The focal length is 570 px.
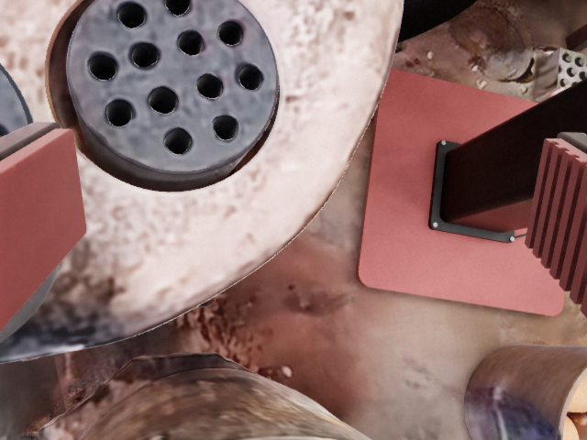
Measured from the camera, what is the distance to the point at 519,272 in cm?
121.3

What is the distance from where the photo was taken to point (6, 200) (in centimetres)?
8.2

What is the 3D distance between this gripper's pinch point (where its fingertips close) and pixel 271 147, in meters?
0.166

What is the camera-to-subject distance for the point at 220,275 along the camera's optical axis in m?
0.253

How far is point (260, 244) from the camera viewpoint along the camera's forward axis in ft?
0.854

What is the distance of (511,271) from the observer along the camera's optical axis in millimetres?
1209

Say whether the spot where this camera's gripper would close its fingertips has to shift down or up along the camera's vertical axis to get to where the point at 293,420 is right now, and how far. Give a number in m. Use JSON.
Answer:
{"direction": "down", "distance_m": 0.139}

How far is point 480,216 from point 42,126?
105.3 centimetres

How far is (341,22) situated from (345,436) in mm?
234

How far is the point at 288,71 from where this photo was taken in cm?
29.2

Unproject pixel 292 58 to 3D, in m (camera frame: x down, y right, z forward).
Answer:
(-0.083, -0.001, 0.292)

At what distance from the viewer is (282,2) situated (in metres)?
0.293

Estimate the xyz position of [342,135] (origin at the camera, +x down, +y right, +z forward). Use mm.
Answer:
(-42, 24, 278)

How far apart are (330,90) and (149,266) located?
0.408 feet

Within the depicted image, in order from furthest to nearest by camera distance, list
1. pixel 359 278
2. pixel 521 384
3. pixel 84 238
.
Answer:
1. pixel 359 278
2. pixel 521 384
3. pixel 84 238

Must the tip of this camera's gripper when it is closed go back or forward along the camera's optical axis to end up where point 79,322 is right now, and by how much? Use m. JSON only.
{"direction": "forward", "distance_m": 0.112}

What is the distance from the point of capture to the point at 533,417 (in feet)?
3.060

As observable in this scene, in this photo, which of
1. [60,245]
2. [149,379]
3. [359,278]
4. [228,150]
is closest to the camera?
[60,245]

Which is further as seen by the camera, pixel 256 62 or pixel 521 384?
pixel 521 384

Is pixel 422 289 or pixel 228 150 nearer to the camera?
pixel 228 150

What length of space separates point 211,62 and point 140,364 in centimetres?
41.2

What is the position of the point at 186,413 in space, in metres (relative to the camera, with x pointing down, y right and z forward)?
(0.140, -0.077, 0.409)

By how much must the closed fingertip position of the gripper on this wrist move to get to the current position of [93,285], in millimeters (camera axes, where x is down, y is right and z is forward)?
(40, -89, 123)

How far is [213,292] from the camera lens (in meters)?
0.251

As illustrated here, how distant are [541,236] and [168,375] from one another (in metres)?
0.553

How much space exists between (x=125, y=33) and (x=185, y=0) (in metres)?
0.037

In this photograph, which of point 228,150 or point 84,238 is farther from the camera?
point 228,150
